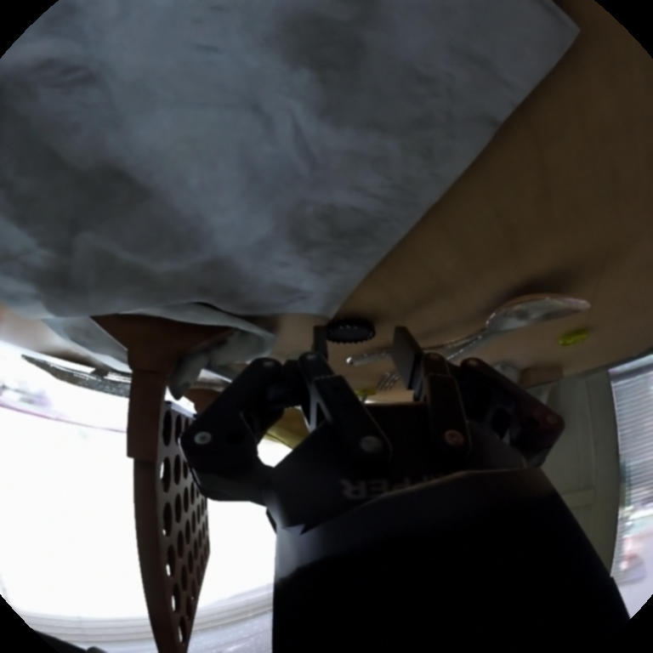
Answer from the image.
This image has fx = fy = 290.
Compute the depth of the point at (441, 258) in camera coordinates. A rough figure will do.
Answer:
About 4 in
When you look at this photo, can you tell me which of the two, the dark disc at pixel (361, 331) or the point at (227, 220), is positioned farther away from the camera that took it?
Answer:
The dark disc at pixel (361, 331)
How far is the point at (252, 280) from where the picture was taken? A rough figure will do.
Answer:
About 5 in
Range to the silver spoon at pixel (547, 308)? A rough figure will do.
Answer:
About 6 in
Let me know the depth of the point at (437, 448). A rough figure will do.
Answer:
About 3 in
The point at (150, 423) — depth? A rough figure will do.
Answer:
About 5 in
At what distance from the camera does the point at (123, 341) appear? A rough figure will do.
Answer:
About 6 in
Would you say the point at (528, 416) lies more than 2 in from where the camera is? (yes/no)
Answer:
Yes
